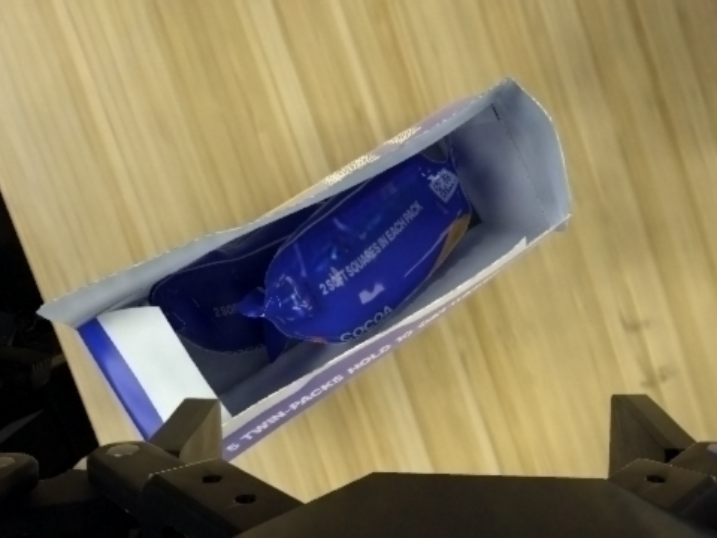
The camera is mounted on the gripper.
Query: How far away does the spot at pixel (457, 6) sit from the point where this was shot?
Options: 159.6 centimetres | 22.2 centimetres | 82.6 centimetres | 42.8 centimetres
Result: 42.8 centimetres
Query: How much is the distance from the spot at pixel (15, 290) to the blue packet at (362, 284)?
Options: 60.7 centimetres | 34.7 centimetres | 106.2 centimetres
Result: 106.2 centimetres
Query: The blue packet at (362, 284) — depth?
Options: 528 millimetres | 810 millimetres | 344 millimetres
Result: 344 millimetres
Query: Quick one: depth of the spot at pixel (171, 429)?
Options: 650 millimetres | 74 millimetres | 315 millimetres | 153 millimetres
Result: 153 millimetres
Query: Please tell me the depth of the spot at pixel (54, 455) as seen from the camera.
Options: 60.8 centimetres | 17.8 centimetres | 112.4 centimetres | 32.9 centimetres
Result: 112.4 centimetres
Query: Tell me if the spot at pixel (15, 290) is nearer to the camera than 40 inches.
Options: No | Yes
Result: No
